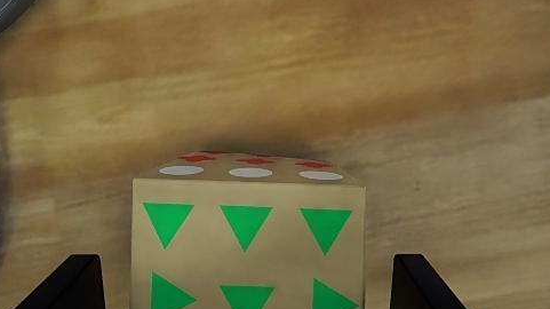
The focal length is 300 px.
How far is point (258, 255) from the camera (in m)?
0.071
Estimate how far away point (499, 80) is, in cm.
12.8
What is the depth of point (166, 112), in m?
0.128
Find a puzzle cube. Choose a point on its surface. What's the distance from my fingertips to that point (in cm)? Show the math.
Where the fingertips would meet: pixel (250, 263), depth ≈ 9.4 cm
Puzzle cube: pixel (231, 298), depth ≈ 7.1 cm
Forward = object depth − fingertip depth = 7.1 − 9.4 = -2.3 cm
Right of the fingertips ≈ -0.3 cm
Down from the fingertips ≈ -0.3 cm
Straight-line distance = √(forward² + right² + down²) = √((-2.3)² + (-0.3)² + (-0.3)²) = 2.3 cm
